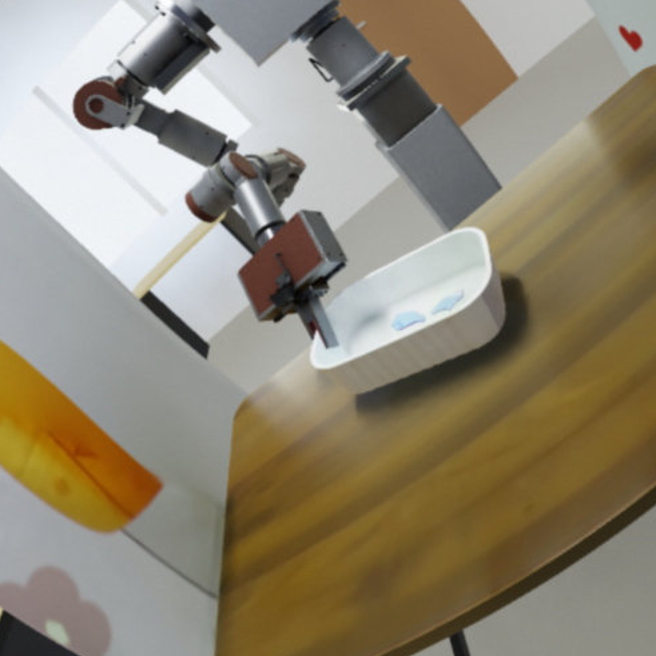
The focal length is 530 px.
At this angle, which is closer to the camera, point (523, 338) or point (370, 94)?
point (523, 338)

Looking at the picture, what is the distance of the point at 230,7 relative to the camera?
2.587ft

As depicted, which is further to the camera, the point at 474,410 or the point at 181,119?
the point at 181,119

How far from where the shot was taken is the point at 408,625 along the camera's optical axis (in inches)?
15.56

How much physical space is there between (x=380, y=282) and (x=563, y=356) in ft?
0.940

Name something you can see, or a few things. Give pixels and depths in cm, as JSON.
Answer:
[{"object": "white storage bin", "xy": [380, 293], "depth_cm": 72.6}]

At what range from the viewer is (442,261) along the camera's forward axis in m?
0.675

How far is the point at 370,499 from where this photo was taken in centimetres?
54.7

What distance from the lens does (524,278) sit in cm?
63.4

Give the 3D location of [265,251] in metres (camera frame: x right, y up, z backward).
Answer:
(-0.086, 0.105, -0.723)

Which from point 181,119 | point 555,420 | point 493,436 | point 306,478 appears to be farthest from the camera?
point 181,119

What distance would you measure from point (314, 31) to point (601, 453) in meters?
0.826

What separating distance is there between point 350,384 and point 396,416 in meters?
0.067

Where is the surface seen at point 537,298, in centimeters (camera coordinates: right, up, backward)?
(24.6, 3.5, -58.9)

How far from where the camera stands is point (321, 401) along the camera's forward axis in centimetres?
76.7

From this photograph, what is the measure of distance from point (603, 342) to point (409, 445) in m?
0.234

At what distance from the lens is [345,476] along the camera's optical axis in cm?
60.5

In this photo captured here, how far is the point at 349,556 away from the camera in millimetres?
503
